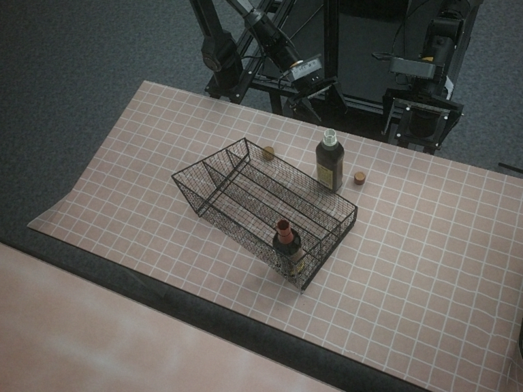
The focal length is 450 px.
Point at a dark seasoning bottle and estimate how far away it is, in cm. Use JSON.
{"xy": [331, 176], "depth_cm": 111.6}
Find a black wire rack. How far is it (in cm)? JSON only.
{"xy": [329, 253], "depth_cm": 108.2}
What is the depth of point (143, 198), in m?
1.27
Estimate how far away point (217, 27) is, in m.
1.21
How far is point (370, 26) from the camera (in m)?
1.49
